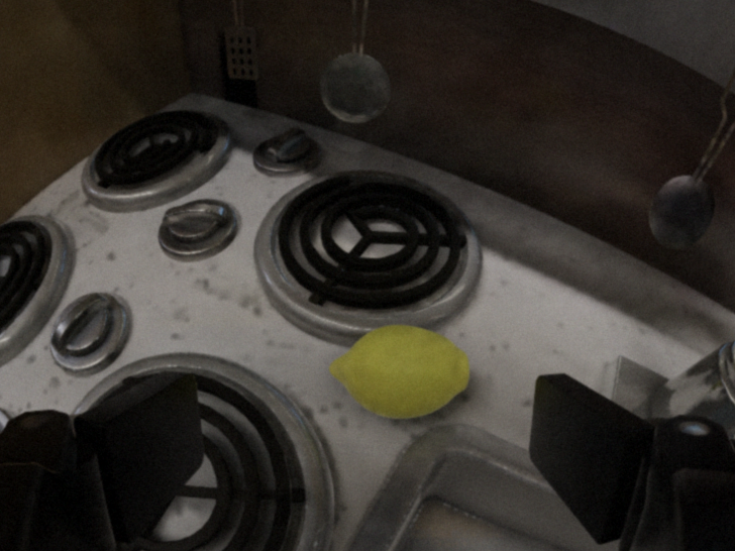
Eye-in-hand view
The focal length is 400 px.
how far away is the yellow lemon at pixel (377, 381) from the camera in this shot It's 149 millimetres away.
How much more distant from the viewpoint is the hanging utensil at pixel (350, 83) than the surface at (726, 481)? By about 197 millimetres.
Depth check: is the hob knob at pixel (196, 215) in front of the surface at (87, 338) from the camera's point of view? no
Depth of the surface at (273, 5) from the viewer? About 260 millimetres.
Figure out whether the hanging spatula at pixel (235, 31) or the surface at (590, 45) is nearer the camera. The surface at (590, 45), it seems.
